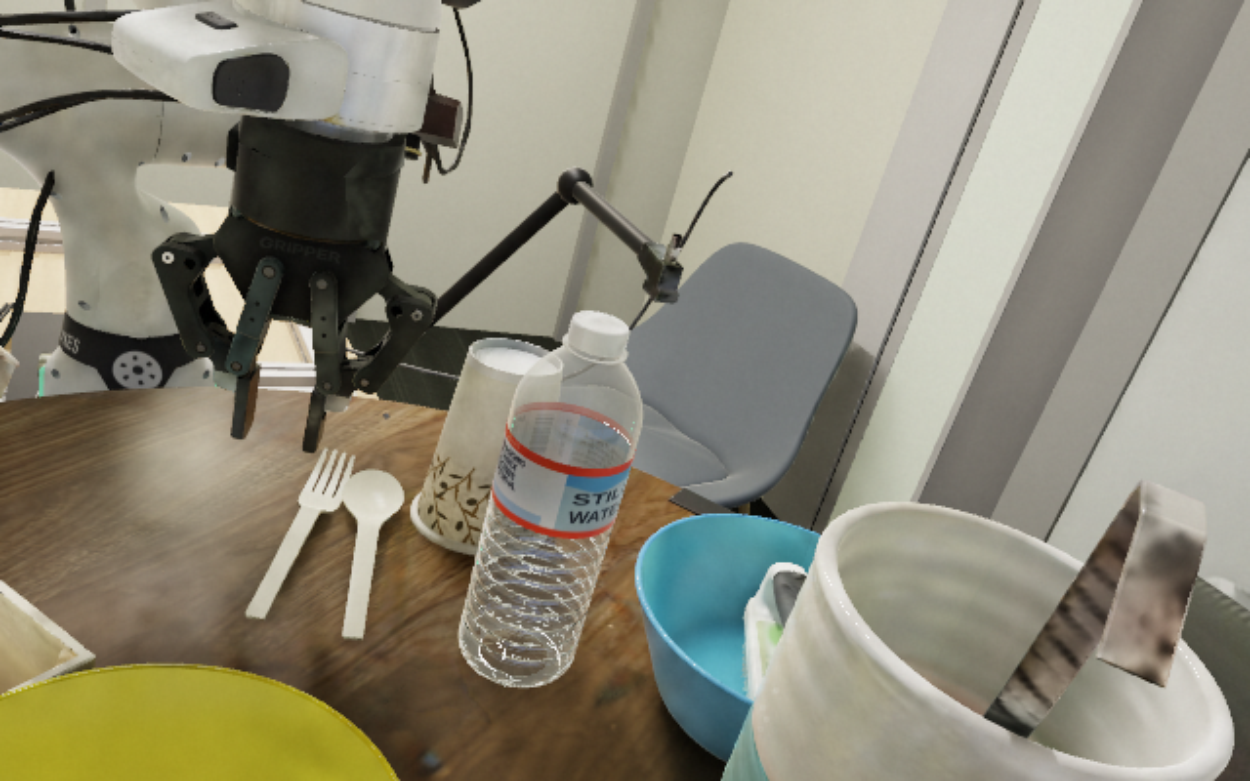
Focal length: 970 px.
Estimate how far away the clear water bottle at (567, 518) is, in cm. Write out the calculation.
Actual span ≈ 6.0 cm
Edge pixels: (490, 498), (610, 530)
Span in pixels = √((610 - 490)² + (530 - 498)²) = 124 px
Depth = focal length × actual span / span in pixels = 970 × 6.0 / 124 = 46.9 cm
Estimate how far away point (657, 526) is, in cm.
67.6
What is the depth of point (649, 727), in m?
0.50
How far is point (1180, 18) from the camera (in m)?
1.83
